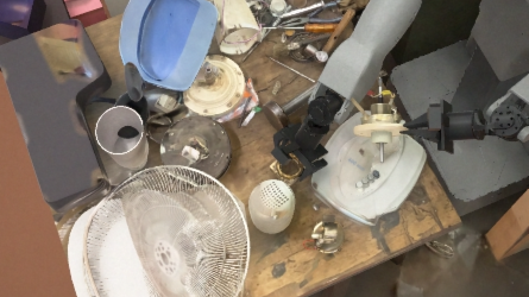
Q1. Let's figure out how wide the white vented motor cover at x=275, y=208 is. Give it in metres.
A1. The span of the white vented motor cover at x=275, y=208 from edge to edge is 0.11 m.

